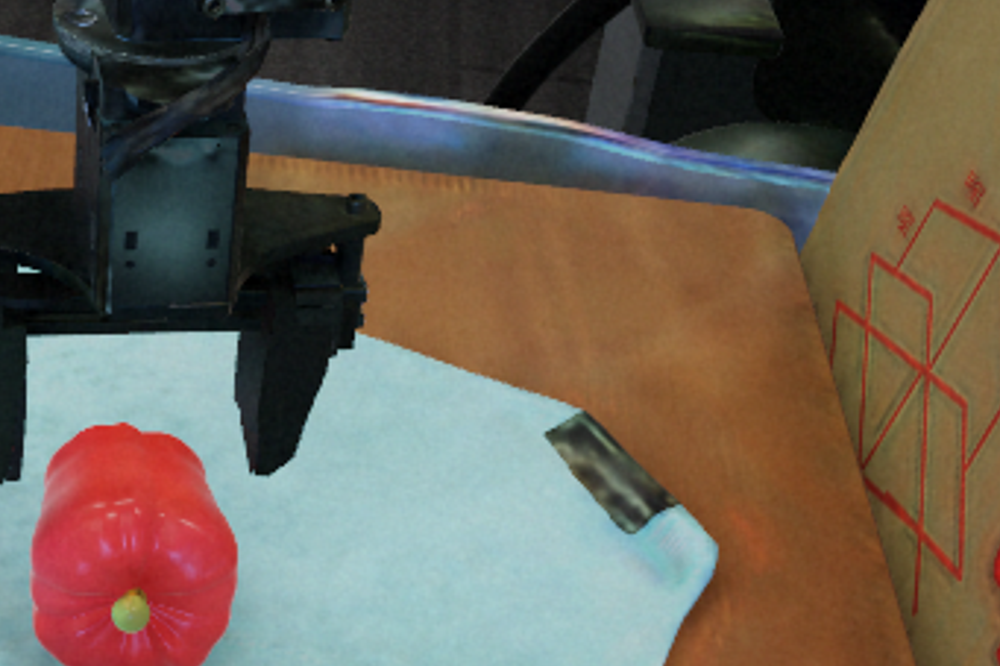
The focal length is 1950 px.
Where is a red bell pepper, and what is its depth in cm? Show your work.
Location: (101, 591)
Edge pixels: (29, 551), (237, 551)
Size in the image = 237 − 29 = 208 px
Actual size ≈ 4.6 cm
Distance = focal length × actual size ÷ size in the image = 1950 × 4.6 ÷ 208 = 43.1 cm
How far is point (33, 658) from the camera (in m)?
0.457
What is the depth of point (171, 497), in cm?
43.7
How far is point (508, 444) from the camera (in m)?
0.547
